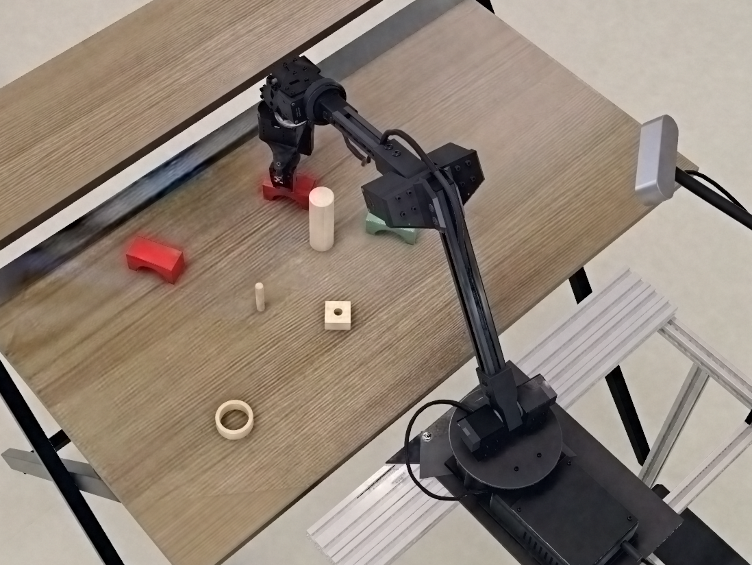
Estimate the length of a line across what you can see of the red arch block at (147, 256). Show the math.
Physical size ≈ 6.8 cm
Endpoints: (128, 250), (182, 269)
Size in the image = √((182 − 128)² + (269 − 250)²) = 57 px
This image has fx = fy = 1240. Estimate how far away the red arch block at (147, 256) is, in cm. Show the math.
Depth = focal length × physical size ÷ size in the image = 1240 × 6.8 ÷ 57 = 147.9 cm
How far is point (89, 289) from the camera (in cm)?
144.6
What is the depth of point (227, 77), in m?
1.464
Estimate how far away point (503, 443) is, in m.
1.244
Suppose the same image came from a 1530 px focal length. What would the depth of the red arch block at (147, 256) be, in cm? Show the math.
Depth = focal length × physical size ÷ size in the image = 1530 × 6.8 ÷ 57 = 182.5 cm
